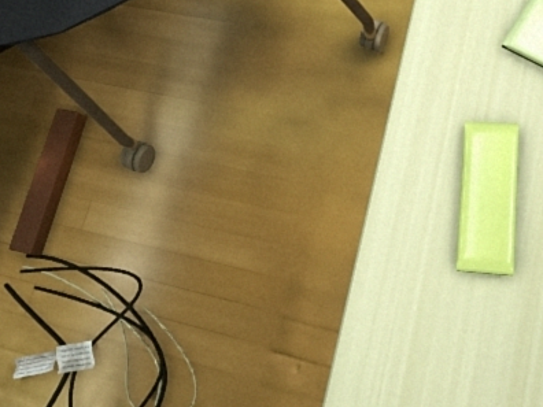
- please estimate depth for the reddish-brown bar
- Around 1.22 meters.
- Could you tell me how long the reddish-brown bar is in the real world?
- Roughly 0.28 meters.
